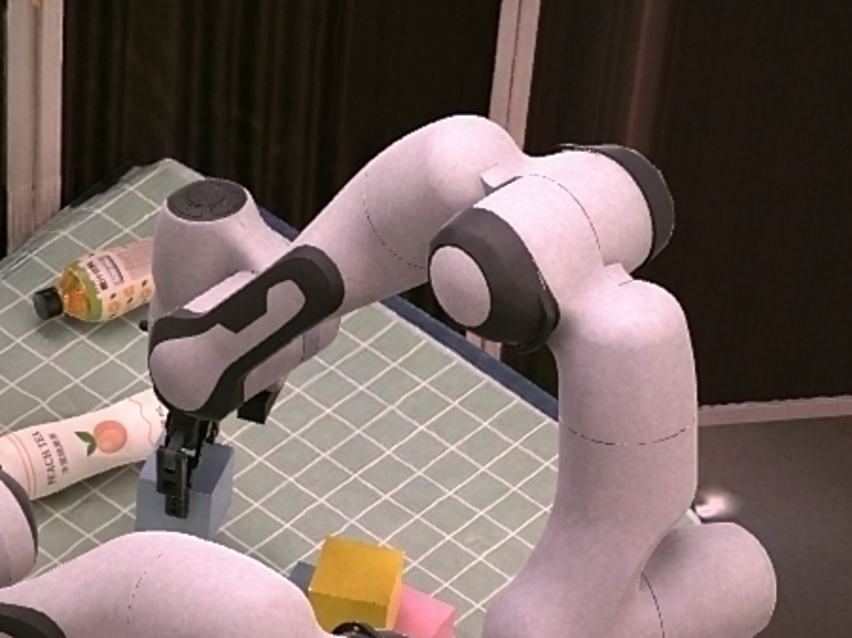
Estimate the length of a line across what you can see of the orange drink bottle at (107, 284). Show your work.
Real span ≈ 6.4 cm
Endpoints: (98, 251), (116, 316)
Apparent span = √((116 − 98)² + (316 − 251)²) = 67 px
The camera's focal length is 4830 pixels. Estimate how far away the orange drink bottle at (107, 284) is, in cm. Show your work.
Distance from the camera = focal length × real span / apparent span = 4830 × 6.4 / 67 = 461.4 cm
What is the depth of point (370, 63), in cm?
492.9
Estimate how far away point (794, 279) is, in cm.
527.9
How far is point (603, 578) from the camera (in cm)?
384.5
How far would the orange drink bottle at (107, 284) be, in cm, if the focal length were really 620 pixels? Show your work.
Distance from the camera = focal length × real span / apparent span = 620 × 6.4 / 67 = 59.2 cm
